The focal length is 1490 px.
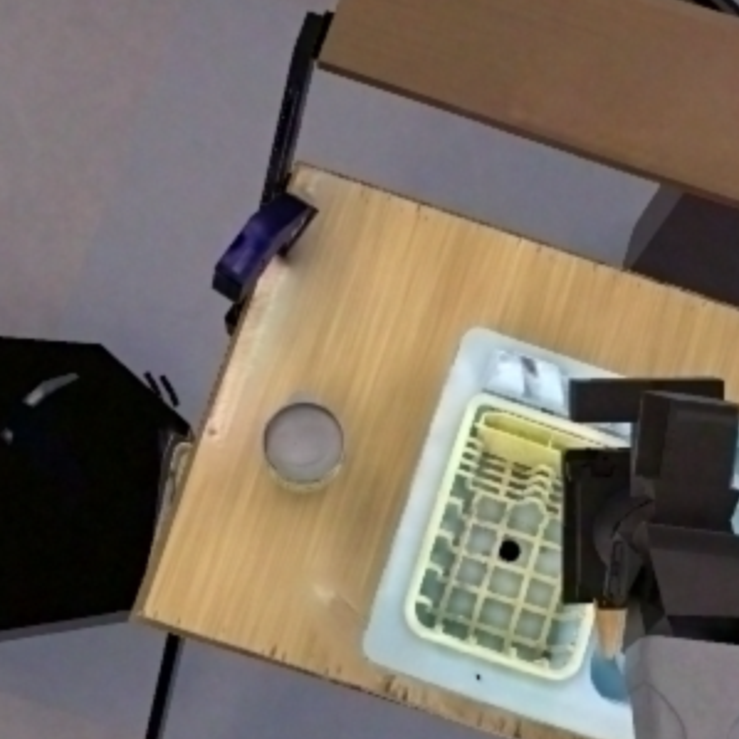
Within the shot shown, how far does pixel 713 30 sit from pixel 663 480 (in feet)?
1.745

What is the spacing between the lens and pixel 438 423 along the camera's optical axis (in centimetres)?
110.3

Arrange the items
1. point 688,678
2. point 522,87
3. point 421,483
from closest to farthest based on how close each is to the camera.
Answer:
1. point 688,678
2. point 421,483
3. point 522,87

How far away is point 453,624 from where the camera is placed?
44.13 inches

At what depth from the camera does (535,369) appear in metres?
1.098

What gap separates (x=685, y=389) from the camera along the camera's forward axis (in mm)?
886

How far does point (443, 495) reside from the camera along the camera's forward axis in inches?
42.65

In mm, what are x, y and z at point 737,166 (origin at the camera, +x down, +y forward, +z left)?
(-160, 1167, -291)

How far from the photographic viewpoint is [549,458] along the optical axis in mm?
1105

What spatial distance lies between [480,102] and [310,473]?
320 millimetres

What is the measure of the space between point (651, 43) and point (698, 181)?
0.398 ft

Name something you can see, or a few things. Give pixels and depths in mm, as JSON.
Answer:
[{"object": "can", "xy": [302, 465], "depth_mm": 1126}, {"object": "yellow dish rack", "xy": [525, 451], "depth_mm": 1108}]

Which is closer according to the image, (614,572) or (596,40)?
(614,572)

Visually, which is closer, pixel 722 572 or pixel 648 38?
pixel 722 572

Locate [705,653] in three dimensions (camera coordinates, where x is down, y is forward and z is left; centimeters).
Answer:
(14.1, 72.9, -16.7)

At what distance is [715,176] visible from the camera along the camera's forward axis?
1.164 m

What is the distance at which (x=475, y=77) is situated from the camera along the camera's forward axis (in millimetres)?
1175

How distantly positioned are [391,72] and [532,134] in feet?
0.396
